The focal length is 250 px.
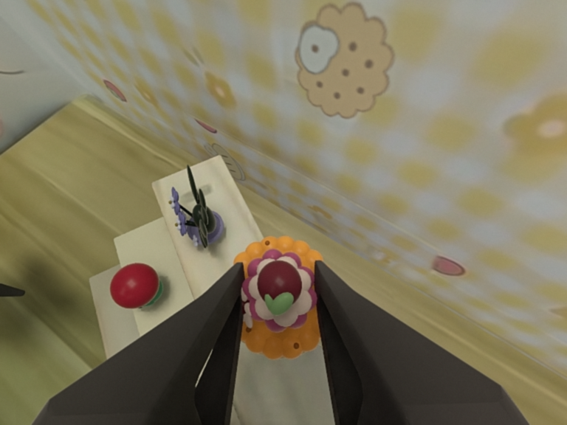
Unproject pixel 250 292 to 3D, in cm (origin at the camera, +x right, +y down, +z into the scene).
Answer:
(-1.2, 3.0, 9.6)

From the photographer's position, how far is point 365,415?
5.5cm

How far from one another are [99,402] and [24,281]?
44.8cm

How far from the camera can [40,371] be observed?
302 mm

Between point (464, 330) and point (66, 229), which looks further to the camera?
point (66, 229)

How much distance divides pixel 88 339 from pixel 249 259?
12.84 inches

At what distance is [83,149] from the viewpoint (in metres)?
0.435

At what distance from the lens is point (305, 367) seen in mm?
163

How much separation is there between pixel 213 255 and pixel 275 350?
10.0 centimetres

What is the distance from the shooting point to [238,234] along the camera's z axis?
0.199 meters

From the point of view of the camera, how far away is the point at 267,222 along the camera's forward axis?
15.05 inches

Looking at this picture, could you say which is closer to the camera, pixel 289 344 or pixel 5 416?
pixel 289 344

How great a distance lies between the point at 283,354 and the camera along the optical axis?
4.36 inches

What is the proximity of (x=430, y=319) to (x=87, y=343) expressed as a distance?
0.436 meters

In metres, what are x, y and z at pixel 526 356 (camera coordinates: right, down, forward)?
(0.299, 0.178, 0.312)

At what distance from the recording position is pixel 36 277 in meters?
0.347

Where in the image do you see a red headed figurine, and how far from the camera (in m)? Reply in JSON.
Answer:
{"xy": [144, 290], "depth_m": 0.194}
